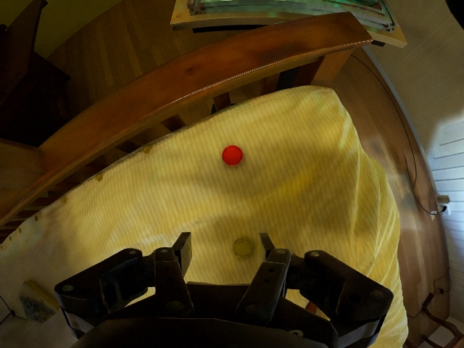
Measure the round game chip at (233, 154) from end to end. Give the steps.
True size ≈ 3.2 cm
Opposite edges: (225, 163), (239, 148)
Size in pixels = √((239 − 225)² + (163 − 148)²) = 21 px
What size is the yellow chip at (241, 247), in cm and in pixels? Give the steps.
True size ≈ 3.1 cm
Opposite edges: (232, 247), (252, 247)
Size in pixels = 252 − 232 = 20 px
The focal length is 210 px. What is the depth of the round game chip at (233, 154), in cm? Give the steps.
Distance from the camera = focal length × true size ÷ size in pixels = 210 × 3.2 ÷ 21 = 32.0 cm
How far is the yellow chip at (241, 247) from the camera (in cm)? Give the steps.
Distance from the camera = focal length × true size ÷ size in pixels = 210 × 3.1 ÷ 20 = 32.5 cm
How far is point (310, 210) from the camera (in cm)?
31.1
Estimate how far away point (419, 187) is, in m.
1.058
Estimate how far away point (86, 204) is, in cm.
34.5
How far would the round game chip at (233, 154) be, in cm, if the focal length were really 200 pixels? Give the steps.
Distance from the camera = focal length × true size ÷ size in pixels = 200 × 3.2 ÷ 21 = 30.5 cm
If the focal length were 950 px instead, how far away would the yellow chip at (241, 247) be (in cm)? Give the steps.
Distance from the camera = focal length × true size ÷ size in pixels = 950 × 3.1 ÷ 20 = 147.2 cm
